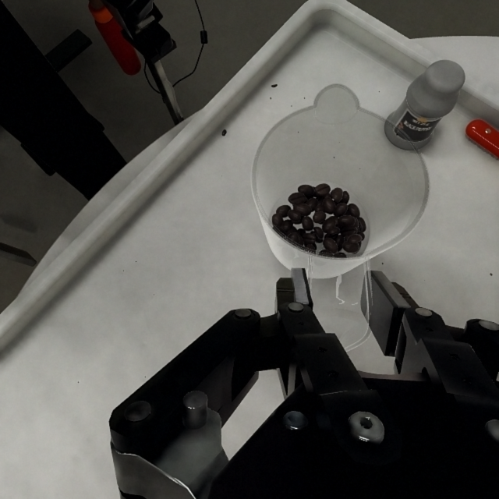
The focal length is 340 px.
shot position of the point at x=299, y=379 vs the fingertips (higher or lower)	lower
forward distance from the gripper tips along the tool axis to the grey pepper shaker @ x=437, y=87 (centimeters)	13.3
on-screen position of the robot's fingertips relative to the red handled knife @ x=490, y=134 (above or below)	below
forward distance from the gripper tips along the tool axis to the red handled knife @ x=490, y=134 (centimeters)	18.1
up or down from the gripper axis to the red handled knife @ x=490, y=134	up
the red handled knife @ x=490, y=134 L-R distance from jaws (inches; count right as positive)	+6.4
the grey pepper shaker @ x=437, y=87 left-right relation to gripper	right
